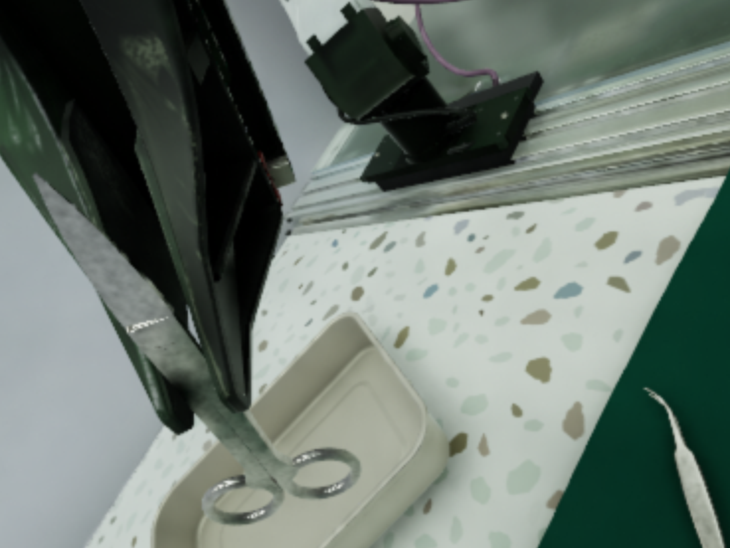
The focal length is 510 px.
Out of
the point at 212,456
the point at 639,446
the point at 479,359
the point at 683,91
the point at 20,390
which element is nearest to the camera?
the point at 639,446

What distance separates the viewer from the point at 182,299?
0.16 metres

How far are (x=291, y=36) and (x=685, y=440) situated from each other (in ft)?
2.45

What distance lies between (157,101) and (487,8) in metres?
0.71

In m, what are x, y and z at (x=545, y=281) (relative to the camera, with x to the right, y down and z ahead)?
(0.123, 0.005, 0.342)

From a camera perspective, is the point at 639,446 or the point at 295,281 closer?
the point at 639,446

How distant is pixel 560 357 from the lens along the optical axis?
29.9 centimetres

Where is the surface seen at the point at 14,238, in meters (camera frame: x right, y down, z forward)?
(-0.380, -0.039, 0.556)

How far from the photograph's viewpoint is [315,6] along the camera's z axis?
417 mm

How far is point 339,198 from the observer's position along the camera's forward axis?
2.221ft

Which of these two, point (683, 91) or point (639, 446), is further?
point (683, 91)

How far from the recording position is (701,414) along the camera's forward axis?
0.745 ft

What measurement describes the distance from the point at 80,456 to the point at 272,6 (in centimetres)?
65.7

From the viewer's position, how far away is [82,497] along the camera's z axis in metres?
0.59

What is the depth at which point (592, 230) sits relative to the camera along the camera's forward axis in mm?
342

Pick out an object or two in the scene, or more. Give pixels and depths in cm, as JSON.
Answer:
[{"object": "silver scissors", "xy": [141, 299], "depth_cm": 11.0}]

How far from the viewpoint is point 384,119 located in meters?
0.47

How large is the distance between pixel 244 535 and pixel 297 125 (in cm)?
57.9
